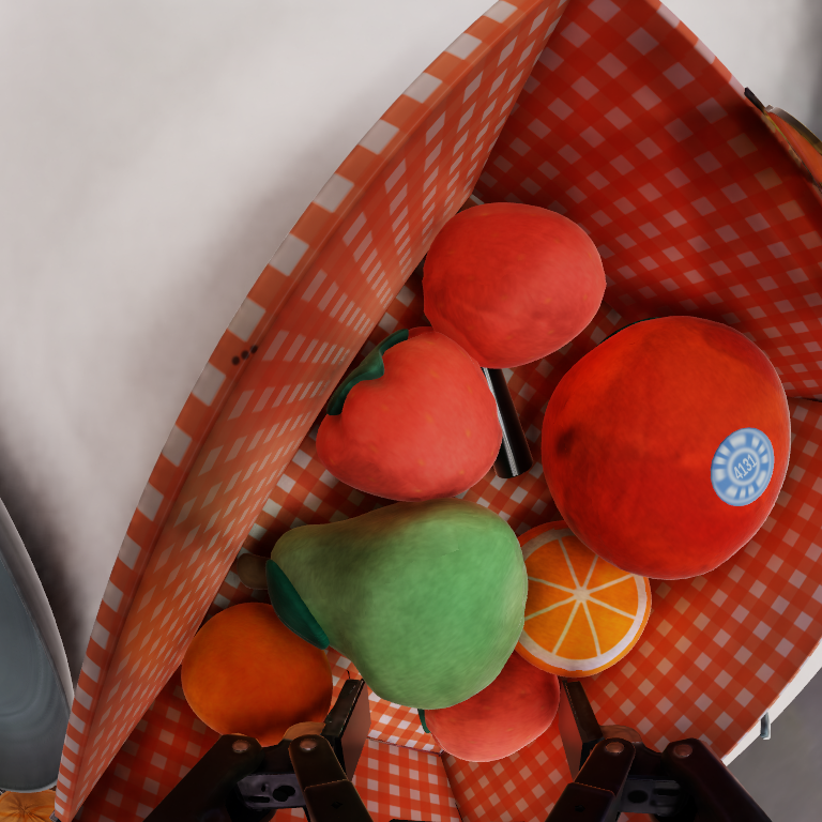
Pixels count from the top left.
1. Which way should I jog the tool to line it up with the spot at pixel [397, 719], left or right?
left
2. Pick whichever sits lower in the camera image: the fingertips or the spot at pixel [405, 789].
the spot at pixel [405, 789]
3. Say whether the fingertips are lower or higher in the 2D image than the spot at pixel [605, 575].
lower
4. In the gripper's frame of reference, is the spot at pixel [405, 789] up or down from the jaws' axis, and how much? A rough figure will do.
6 cm down
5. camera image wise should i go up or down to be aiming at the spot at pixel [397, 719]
down
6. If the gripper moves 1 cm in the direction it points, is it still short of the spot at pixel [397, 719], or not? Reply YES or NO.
YES
